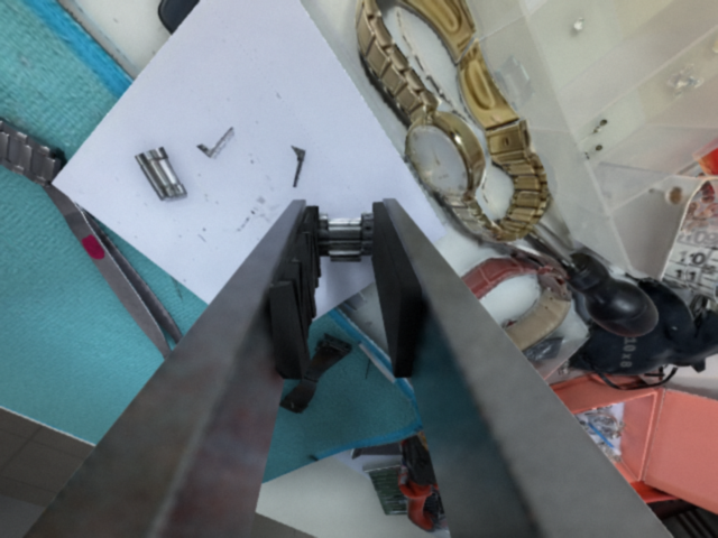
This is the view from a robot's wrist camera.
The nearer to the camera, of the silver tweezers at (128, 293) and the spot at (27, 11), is the spot at (27, 11).
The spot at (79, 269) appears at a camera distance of 0.138 meters.
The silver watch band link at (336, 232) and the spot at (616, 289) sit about 0.153 meters from each other.
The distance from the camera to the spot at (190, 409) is 0.023 meters.
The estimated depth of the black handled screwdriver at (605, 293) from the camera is 0.144 meters.
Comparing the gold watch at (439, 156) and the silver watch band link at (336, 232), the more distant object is the gold watch.
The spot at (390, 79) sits 0.097 meters from the camera.
